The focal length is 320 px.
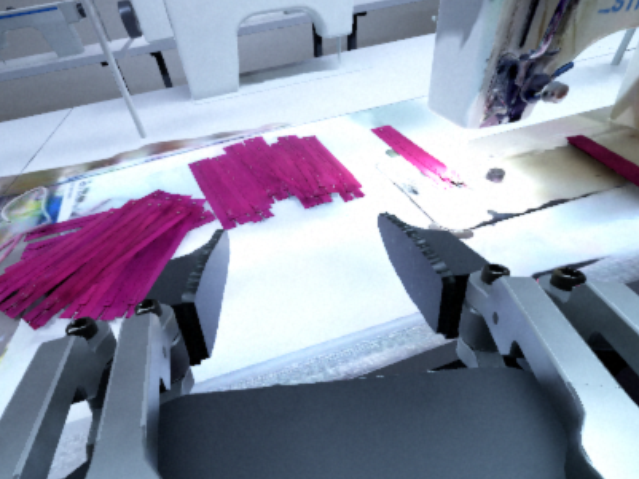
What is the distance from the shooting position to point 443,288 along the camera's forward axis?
8.2 centimetres

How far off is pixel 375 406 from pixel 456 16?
404 millimetres

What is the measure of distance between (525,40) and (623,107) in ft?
1.086

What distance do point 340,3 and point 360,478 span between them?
39.61 inches

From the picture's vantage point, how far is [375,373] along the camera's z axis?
0.855 feet

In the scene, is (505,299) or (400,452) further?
(505,299)

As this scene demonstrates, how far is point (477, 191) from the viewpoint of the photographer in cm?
43.4

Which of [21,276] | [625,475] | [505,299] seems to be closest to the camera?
[625,475]

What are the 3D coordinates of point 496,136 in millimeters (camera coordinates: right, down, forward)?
(273, -163, 548)

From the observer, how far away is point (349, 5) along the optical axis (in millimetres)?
843

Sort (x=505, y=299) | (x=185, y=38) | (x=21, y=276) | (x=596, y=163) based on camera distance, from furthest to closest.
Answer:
(x=185, y=38) > (x=596, y=163) > (x=21, y=276) > (x=505, y=299)

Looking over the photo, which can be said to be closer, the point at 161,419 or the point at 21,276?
the point at 161,419

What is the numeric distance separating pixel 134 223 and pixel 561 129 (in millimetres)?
649

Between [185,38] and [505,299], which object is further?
[185,38]

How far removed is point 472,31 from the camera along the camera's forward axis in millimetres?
329

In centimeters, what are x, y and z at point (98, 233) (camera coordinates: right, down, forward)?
(-29.3, -0.8, 39.4)

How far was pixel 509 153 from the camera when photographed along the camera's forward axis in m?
0.503

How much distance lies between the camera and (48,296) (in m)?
0.323

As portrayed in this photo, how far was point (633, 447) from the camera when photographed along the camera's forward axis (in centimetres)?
3.5

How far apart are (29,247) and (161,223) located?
189mm

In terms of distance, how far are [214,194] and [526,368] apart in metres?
0.450

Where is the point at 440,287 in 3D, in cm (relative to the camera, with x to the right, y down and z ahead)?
(2.9, 1.2, 8.3)

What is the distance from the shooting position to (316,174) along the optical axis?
19.06 inches
